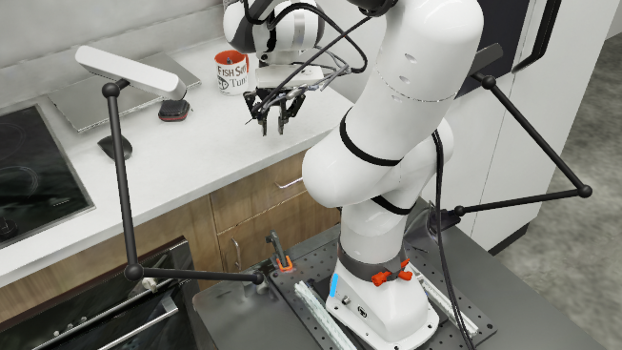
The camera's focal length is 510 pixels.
> Would you say the black zipped case @ (x=182, y=110) sits under 3 metres away from the camera?
yes
> Tell me how far it is between the black zipped case @ (x=182, y=110) and the white mug @ (x=238, y=72). No need to be exact. Use a full sentence.
From the black zipped case @ (x=182, y=110) to the white mug @ (x=238, y=72) it is 0.2 metres.
> Estimate how far from the lens the white mug @ (x=238, y=72) is. No need to be exact. Use a full sentence.
From the lens, the white mug @ (x=238, y=72) is about 1.3 metres away.
> Please tell me the depth of the surface at (x=579, y=211) as seen from the camera. No need to be exact. Use a full sentence.
By my estimate, the surface at (x=579, y=211) is 2.3 metres from the camera.
> Please report the distance between the lens and the surface at (x=103, y=148). No need to be exact. Use a full sentence.
The surface at (x=103, y=148) appears at a camera distance of 1.2 metres.
> How much distance separates the camera from the surface at (x=145, y=116)? No need to be exact. Use a full sentence.
Seen from the camera, the surface at (x=145, y=116) lies at a depth of 1.3 metres.
> At what distance from the camera does the surface at (x=129, y=93) appear? No need to be exact. Use a full sentence.
From where the picture was taken, the surface at (x=129, y=93) is about 1.4 metres away.
> I want to know how far the surface at (x=103, y=148) is from the surface at (x=145, y=116). No need to be exact. Use a full sentence.
The surface at (x=103, y=148) and the surface at (x=145, y=116) sit about 0.2 metres from each other.
